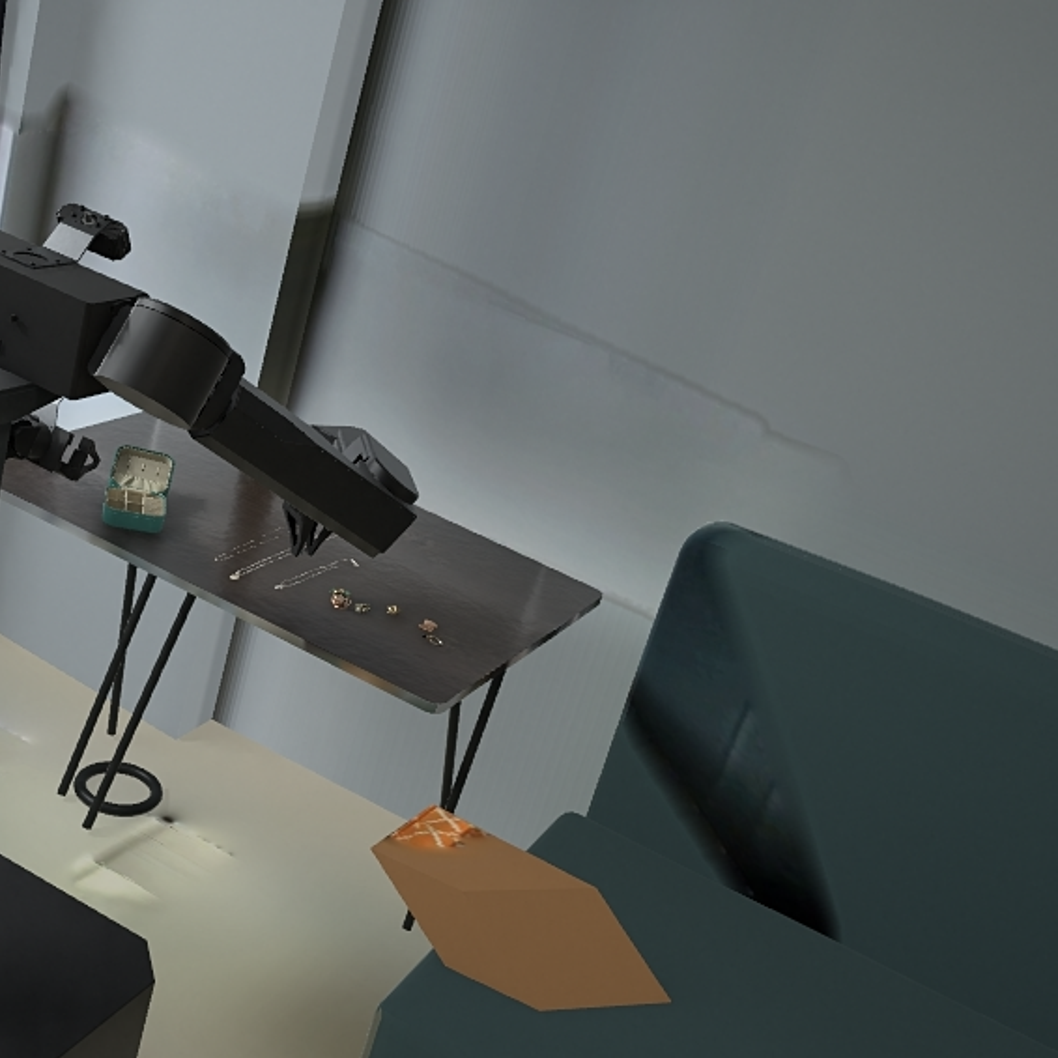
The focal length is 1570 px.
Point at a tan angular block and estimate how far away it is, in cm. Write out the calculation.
Location: (537, 916)
Edges: (370, 849), (666, 1001)
Span in pixels = √((666 - 370)² + (1001 - 849)²) = 333 px
Real span ≈ 48.4 cm
Depth = focal length · real span / span in pixels = 1570 · 48.4 / 333 = 228.2 cm
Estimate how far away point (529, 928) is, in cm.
220.4
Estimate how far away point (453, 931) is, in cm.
218.9
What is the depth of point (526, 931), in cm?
220.0
